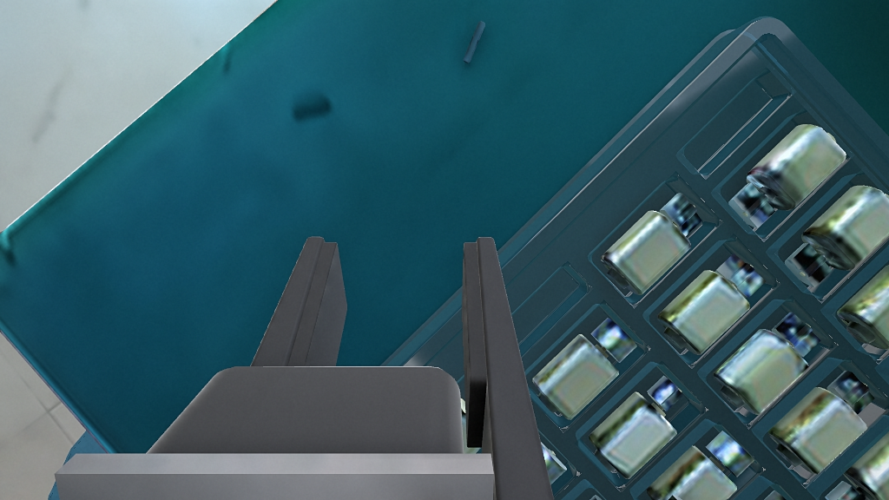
**Which side would I find the beige motor at <819, 413> on relative to my fingers, left or right? Answer in a sentence.**
The answer is right.

**Camera view: pixel <877, 321> left or right of the gripper? Answer in a sentence.**
It's right for pixel <877, 321>.

**Measure the sideways offset of pixel <699, 283> from the jaws. Tell me briefly.**
Best guess: 10.3 cm right.

**How much left-right adjustment before the fingers are lined up with pixel <622, 345>? Tell me briefly.**
7.4 cm right, roughly.

